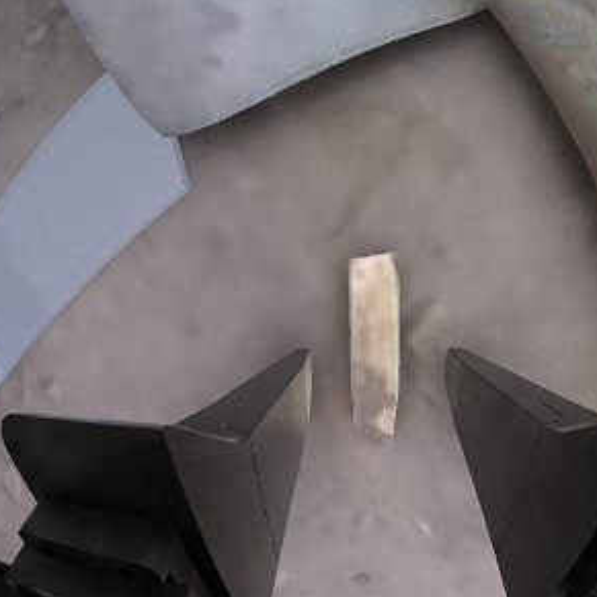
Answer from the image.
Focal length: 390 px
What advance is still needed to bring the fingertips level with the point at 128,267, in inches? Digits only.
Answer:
0.3
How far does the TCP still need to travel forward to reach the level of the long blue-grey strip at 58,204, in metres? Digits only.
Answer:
0.005
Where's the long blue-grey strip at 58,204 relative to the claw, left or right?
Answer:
left
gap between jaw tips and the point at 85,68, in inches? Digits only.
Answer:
5.4
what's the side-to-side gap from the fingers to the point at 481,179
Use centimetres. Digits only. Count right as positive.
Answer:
+2.9
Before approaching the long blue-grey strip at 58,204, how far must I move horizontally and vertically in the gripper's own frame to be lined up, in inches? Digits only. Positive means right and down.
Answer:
[-3.9, -2.1]
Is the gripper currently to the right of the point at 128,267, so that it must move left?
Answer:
yes
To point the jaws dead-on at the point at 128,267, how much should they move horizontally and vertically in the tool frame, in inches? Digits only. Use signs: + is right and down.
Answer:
[-3.0, -1.1]
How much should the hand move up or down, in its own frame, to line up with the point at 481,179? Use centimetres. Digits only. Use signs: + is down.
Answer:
-5.3
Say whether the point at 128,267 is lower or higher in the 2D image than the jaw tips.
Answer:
higher
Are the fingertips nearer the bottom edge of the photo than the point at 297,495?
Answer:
no
